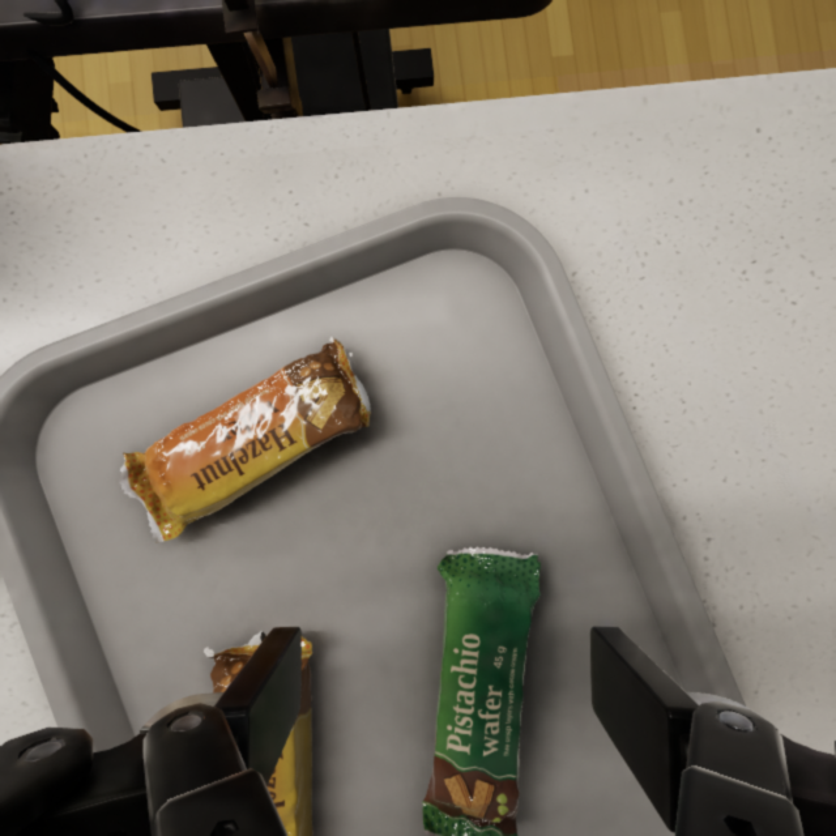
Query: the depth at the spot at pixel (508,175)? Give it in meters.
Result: 0.247 m.
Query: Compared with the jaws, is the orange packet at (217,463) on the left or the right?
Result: Left.
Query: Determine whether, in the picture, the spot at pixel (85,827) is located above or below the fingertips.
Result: Below.
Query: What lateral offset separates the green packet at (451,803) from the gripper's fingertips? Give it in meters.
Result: Right by 0.008 m.
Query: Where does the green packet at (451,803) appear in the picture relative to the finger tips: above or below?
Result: Below.
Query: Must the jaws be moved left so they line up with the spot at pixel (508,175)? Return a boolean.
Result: False
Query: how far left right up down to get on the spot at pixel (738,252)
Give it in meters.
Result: Right by 0.168 m, up by 0.158 m.
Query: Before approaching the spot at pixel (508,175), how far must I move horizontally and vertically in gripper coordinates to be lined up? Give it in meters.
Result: Right by 0.042 m, up by 0.200 m.
